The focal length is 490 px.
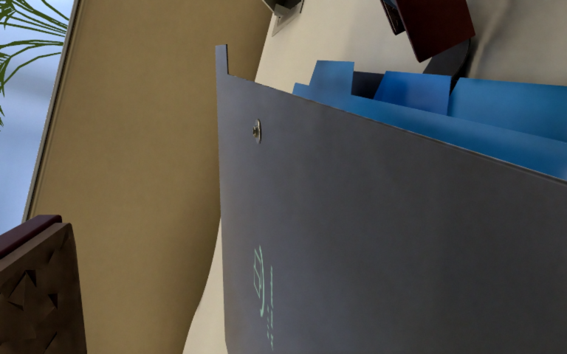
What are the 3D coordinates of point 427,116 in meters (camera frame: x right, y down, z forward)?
(0.052, -0.022, 0.174)

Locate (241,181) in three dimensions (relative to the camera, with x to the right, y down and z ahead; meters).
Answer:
(-0.023, 0.003, 0.262)

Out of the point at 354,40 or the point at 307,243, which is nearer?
the point at 307,243

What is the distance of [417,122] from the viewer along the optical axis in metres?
0.18

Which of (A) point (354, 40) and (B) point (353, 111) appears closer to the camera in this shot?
(B) point (353, 111)

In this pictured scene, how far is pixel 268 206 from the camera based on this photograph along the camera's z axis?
191mm

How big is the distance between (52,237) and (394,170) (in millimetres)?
53

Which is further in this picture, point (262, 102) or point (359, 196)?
point (262, 102)

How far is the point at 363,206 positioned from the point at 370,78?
0.20 metres

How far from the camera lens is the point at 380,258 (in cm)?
8.9

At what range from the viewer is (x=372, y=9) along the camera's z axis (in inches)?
12.78

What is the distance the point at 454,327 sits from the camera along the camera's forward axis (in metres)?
0.07

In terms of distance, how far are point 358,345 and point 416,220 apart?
4.1 cm

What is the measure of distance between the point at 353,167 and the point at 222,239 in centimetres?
29.1

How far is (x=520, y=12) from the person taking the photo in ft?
0.59

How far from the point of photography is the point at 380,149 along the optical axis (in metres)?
0.09

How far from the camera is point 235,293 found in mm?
314
